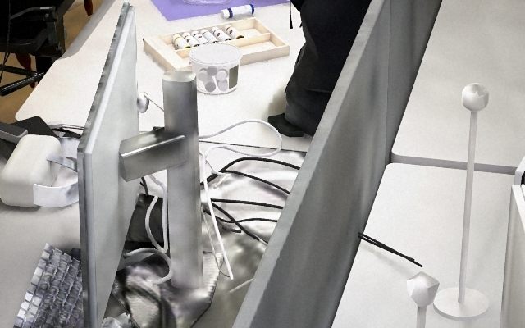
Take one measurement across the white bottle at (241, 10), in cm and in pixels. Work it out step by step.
Physical size: about 6.4 cm
Edge pixels: (228, 13), (254, 8)
Apparent size = sqrt((254 - 228)^2 + (13 - 8)^2) = 26 px
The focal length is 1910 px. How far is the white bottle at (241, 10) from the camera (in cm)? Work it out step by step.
Distance = focal length * physical size / apparent size = 1910 * 6.4 / 26 = 470.2 cm
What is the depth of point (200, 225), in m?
3.393
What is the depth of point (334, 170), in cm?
321.3
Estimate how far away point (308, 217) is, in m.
2.994
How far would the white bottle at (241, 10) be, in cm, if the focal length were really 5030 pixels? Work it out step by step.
Distance = focal length * physical size / apparent size = 5030 * 6.4 / 26 = 1238.2 cm
